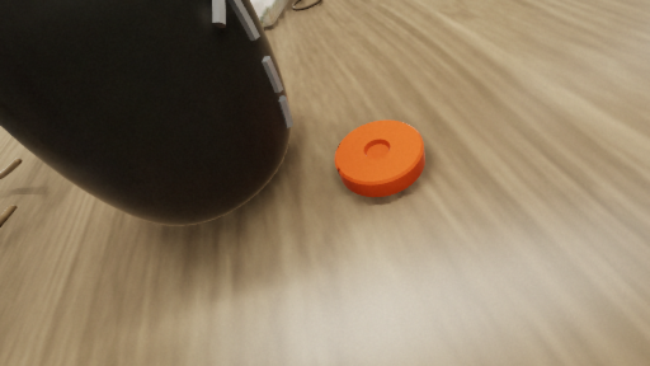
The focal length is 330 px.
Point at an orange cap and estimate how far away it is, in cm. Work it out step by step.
Pixel: (363, 154)
Edges: (335, 158), (425, 158)
Span in the image = 425 - 335 = 90 px
True span ~ 3.5 cm
Depth = focal length * true span / span in the image = 330 * 3.5 / 90 = 12.8 cm
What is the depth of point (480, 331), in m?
0.087
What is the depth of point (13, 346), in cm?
13.5
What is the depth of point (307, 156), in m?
0.155
